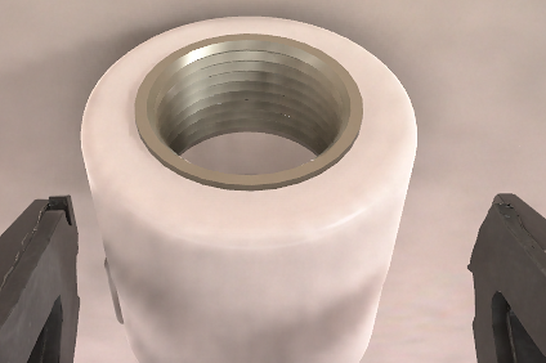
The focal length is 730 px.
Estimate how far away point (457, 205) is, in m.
0.138
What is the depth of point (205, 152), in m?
0.112
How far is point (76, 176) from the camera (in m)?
0.131
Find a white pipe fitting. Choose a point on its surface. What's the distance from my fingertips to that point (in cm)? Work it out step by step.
Where the fingertips would meet: pixel (274, 227), depth ~ 10.9 cm
White pipe fitting: pixel (278, 193), depth ~ 8.1 cm
Forward = object depth - fingertip depth = 8.1 - 10.9 = -2.8 cm
Right of the fingertips ~ -0.1 cm
Down from the fingertips ~ -0.6 cm
Distance = sqrt(forward**2 + right**2 + down**2) = sqrt((-2.8)**2 + (-0.1)**2 + (-0.6)**2) = 2.9 cm
